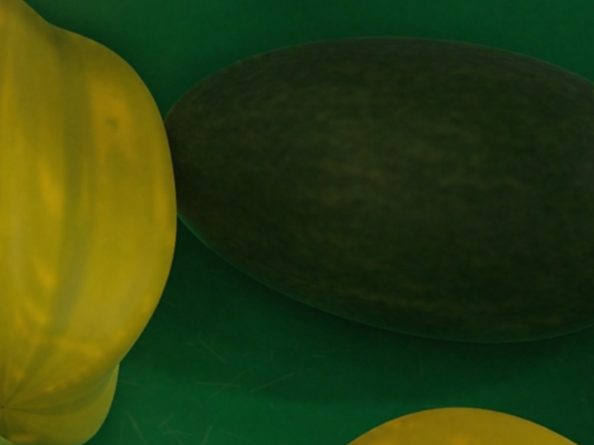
Query: What distance is the avocado at <401, 147> from the camera at?
Result: Approx. 45.8 cm.
Query: How far does the spot at <212, 142> lie from the point of view of this shot?
Result: Approx. 47.4 cm.
Query: Depth of the spot at <110, 0> from the viewer?
Result: Approx. 51.3 cm.
Query: What is the depth value of the spot at <315, 409>?
Result: Approx. 47.5 cm.
Query: Give an estimate of the distance between the avocado at <401, 147> and the spot at <152, 279>.
Result: Approx. 5.1 cm.
Query: Can you tell how far the spot at <214, 107> is from the camera?
Result: Approx. 47.7 cm.
